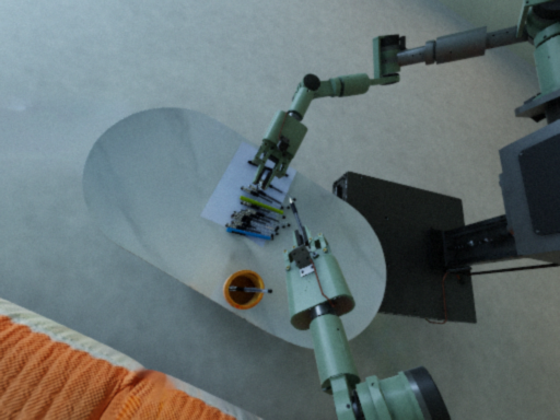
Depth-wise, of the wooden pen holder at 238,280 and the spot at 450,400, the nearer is the wooden pen holder at 238,280.
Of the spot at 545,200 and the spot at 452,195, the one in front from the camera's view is the spot at 545,200.
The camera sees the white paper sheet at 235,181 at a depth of 0.9 meters.
